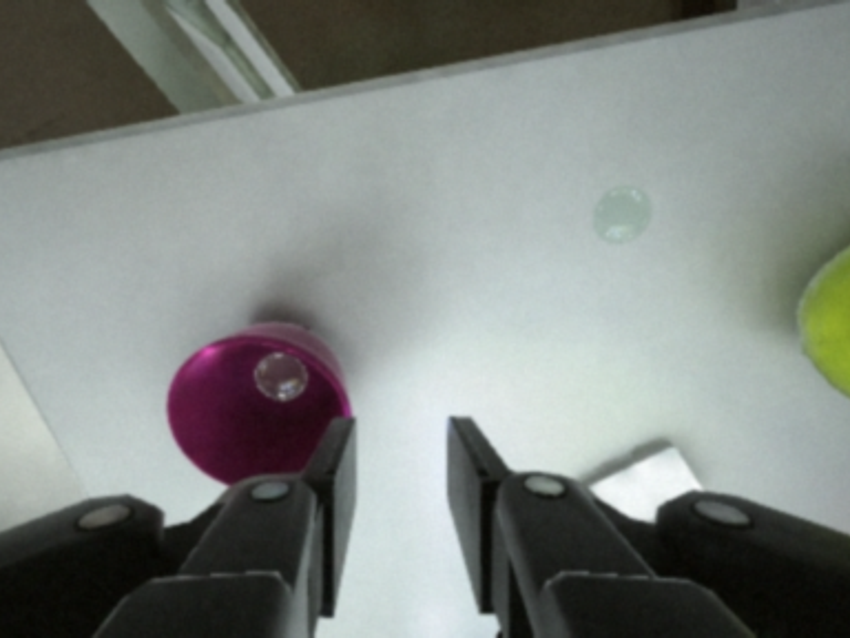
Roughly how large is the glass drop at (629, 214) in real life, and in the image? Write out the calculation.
Physical span ≈ 1.9 cm
Endpoints: (593, 214), (652, 214)
Apparent span = 652 - 593 = 59 px
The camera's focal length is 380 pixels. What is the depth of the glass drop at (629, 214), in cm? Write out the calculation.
Depth = focal length * physical span / apparent span = 380 * 1.9 / 59 = 12.2 cm
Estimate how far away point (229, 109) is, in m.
0.123
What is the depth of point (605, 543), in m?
0.039
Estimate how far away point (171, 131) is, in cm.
12.5
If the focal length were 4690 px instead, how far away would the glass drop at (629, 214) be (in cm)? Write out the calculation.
Depth = focal length * physical span / apparent span = 4690 * 1.9 / 59 = 151.0 cm
